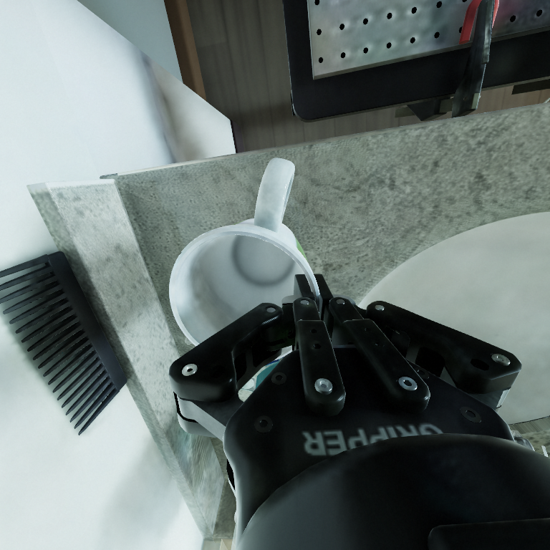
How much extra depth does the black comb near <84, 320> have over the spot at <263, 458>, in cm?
16.2 cm

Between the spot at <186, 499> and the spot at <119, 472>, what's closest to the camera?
the spot at <119, 472>

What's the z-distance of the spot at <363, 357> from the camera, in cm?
9.0 cm

